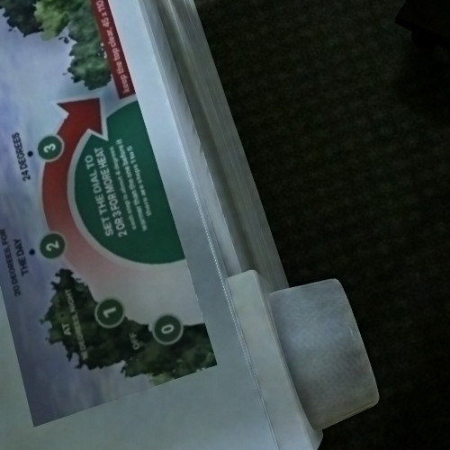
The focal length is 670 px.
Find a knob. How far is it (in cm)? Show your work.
Location: (323, 319)
Edges: (302, 285), (346, 418)
Size in pixels = sqrt((346 - 302)^2 + (418 - 285)^2) = 140 px
Real size ≈ 5.9 cm
Distance from the camera = focal length * real size / size in pixels = 670 * 5.9 / 140 = 28.2 cm
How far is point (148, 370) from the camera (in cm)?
26.2
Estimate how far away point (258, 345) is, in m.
0.27
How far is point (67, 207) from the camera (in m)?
0.28
